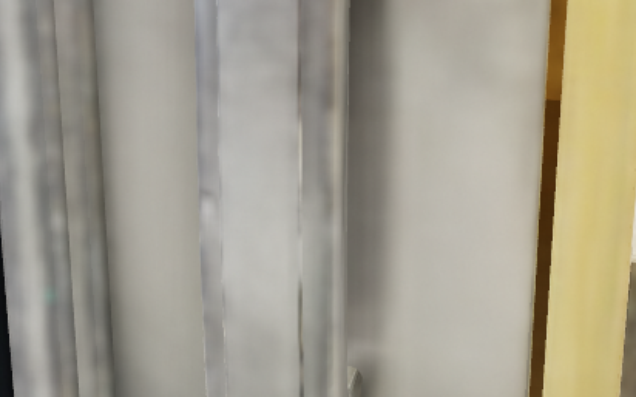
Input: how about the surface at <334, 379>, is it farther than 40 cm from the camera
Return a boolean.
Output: False
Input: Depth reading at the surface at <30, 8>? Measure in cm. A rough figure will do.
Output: 20 cm.
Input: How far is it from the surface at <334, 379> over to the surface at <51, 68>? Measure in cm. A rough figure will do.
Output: 6 cm.
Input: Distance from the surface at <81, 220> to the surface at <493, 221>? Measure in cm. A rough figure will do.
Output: 6 cm.
